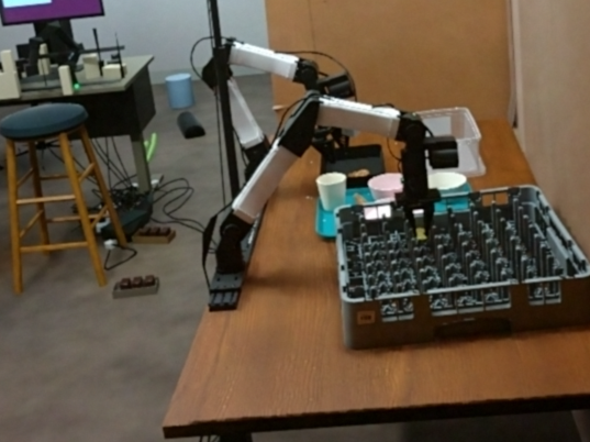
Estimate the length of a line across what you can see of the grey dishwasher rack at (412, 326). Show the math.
Physical span ≈ 50.2 cm
Opposite edges: (339, 279), (580, 252)
Span in pixels = √((580 - 339)² + (279 - 252)²) = 243 px
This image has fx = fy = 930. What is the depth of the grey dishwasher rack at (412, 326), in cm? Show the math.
Distance = focal length × physical span / span in pixels = 930 × 50.2 / 243 = 192.1 cm
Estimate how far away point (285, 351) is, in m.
1.838
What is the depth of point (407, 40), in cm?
305.0
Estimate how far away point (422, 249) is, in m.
2.135
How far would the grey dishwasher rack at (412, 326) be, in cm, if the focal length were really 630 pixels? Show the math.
Distance = focal length × physical span / span in pixels = 630 × 50.2 / 243 = 130.1 cm
